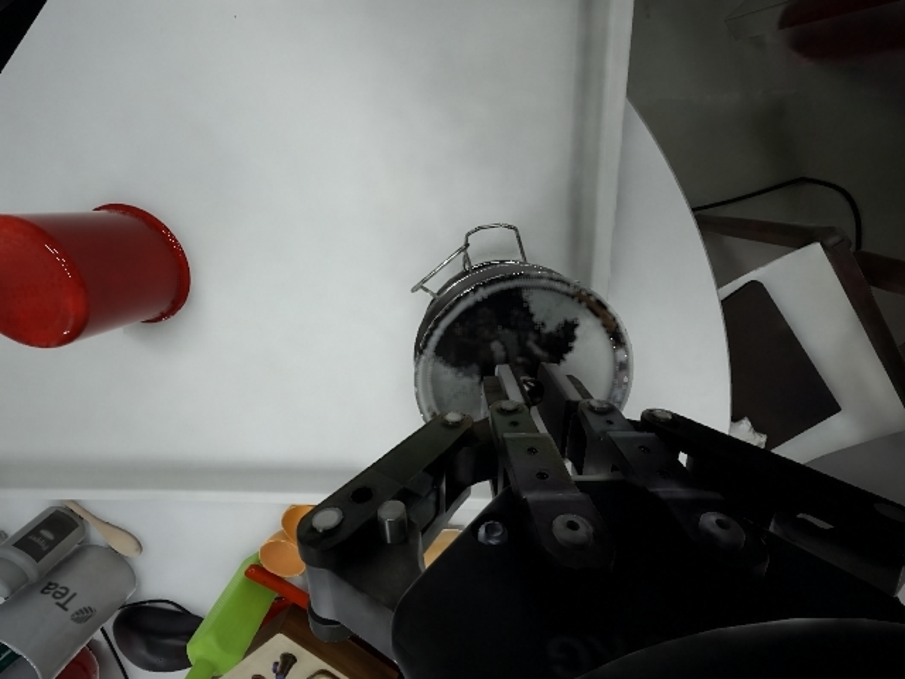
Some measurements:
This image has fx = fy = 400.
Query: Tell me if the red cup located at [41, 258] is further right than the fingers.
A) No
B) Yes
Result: A
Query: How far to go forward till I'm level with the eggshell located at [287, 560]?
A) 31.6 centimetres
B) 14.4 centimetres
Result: B
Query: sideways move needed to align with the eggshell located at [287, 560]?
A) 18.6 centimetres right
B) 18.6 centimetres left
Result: B
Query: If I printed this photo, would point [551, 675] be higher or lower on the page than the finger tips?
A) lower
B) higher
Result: A
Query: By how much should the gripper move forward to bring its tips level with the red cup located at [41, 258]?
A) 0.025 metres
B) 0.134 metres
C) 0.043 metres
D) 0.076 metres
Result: D
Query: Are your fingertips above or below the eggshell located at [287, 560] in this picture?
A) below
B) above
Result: B
